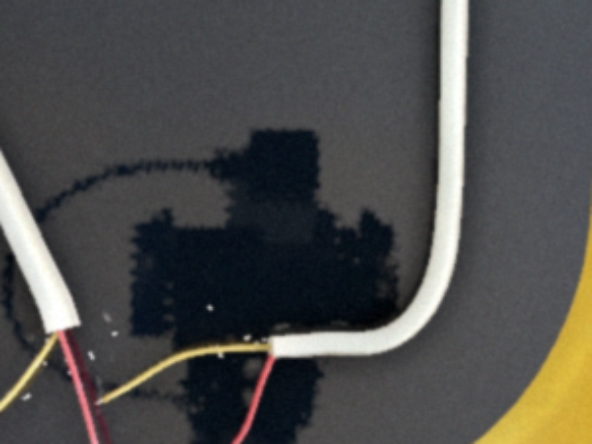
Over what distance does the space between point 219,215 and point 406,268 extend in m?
0.056

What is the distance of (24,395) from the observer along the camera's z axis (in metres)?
0.403

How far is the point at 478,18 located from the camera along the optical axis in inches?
15.92

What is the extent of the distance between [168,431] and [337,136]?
99 mm

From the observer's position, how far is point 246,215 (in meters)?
0.404

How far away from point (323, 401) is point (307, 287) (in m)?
0.033

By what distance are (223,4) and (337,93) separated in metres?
0.042

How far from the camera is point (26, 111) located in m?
0.403

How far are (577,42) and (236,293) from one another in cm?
12.3

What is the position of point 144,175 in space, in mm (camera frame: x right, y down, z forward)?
(-44, -13, 403)

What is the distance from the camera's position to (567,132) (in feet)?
1.329

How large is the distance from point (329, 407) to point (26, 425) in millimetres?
88

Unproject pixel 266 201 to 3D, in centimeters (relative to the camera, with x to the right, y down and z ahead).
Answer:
(-0.9, -0.6, 40.4)

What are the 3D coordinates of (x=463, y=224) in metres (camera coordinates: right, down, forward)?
(0.049, 0.001, 0.405)

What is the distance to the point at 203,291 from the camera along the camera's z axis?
0.404 meters

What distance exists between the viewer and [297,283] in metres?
0.404

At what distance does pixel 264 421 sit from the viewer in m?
0.404

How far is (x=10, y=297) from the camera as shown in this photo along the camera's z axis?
403 mm
